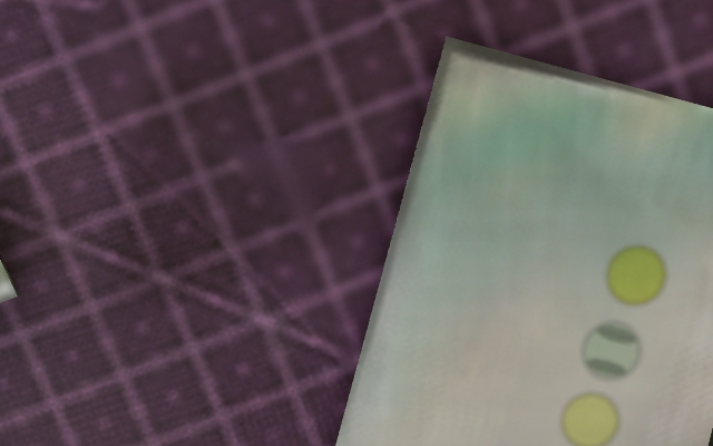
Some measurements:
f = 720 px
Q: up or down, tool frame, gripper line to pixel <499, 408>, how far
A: Relative to where the jaws point in the wrist view, pixel <499, 408> is 1.9 centimeters down.
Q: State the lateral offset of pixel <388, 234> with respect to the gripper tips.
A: Relative to the jaws, the side-to-side position of pixel <388, 234> is 0.6 centimeters to the right.
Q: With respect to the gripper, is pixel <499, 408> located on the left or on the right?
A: Pixel <499, 408> lies to the gripper's right.
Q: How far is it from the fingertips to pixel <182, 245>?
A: The separation between the fingertips and pixel <182, 245> measures 3.5 centimeters.
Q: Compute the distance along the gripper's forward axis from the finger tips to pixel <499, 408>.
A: The along-axis distance from the fingertips to pixel <499, 408> works out to 2.1 centimeters.
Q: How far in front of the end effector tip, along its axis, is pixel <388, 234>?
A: The approach depth from the fingertips to pixel <388, 234> is about 2.9 centimeters.
